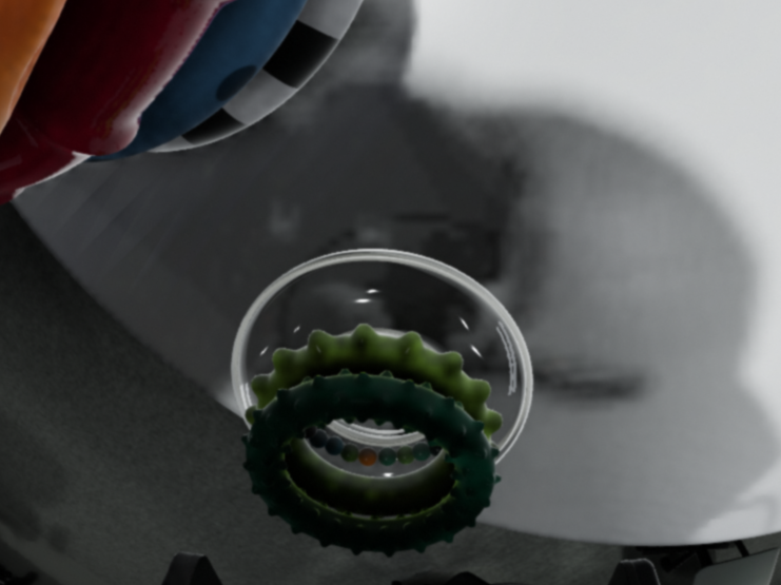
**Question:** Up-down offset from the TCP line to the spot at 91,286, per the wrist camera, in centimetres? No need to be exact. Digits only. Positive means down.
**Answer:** -3

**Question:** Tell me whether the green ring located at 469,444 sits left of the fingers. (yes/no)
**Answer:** No

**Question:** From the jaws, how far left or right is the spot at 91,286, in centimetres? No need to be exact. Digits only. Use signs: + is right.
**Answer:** -11

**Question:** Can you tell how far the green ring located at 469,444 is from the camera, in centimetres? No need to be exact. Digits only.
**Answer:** 10

